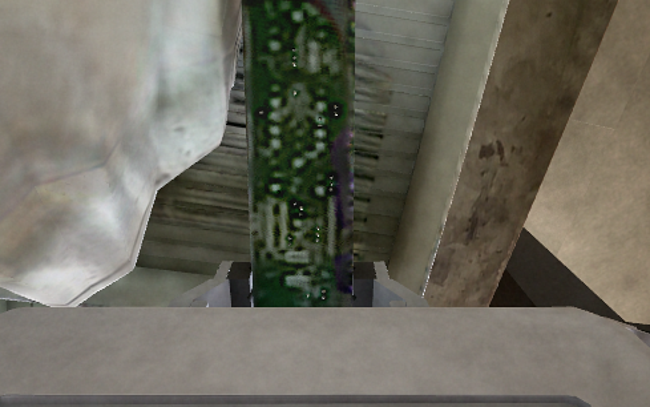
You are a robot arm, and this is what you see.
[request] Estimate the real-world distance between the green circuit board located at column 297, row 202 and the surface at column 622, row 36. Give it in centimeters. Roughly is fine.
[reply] 145cm.
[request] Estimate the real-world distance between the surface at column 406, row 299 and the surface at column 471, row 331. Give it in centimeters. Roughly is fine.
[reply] 3cm.
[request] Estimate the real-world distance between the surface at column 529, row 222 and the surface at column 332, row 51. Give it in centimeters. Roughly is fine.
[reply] 145cm.
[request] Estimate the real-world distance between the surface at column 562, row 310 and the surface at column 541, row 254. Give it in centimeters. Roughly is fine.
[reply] 80cm.
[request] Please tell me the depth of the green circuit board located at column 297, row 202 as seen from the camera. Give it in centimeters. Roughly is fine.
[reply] 17cm.
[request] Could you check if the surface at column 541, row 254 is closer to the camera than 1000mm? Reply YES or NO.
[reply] YES.
